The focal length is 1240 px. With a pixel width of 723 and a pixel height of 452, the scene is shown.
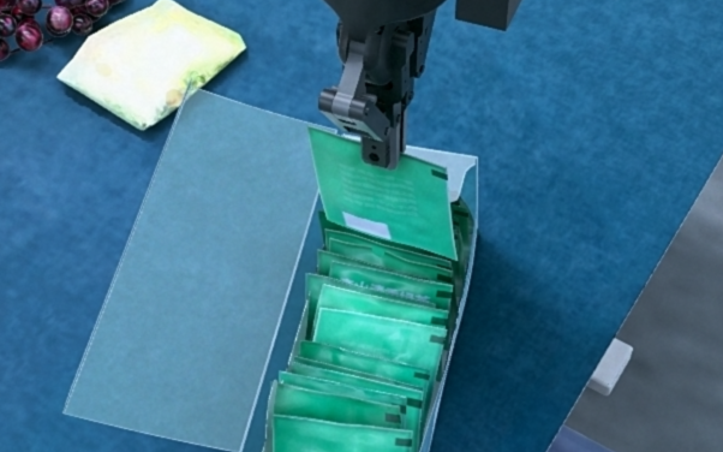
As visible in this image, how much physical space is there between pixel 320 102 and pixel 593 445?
647 millimetres

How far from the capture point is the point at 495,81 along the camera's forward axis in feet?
3.183

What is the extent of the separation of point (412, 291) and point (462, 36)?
0.931ft

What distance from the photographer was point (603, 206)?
0.900 metres

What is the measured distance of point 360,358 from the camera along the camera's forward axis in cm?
78.8

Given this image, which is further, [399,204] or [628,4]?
[628,4]

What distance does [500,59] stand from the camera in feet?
3.222

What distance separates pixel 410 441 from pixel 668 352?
0.987 meters

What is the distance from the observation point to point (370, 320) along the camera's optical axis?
792mm

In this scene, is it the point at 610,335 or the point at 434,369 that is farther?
the point at 610,335

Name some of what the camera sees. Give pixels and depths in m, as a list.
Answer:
- green sachet (386, 261): 0.809 m
- pale yellow tissue pack (143, 60): 0.963 m

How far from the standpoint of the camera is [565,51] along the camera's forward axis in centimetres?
98.4

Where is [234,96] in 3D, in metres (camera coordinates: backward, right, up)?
(-0.973, -0.099, 0.101)

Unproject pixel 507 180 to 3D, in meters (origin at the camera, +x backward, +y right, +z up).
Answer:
(-0.916, 0.108, 0.033)

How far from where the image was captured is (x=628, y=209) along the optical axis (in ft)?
2.942

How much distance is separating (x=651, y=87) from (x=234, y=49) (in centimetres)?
32.7

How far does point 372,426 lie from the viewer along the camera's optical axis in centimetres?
73.6

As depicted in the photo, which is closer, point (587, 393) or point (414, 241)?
point (414, 241)
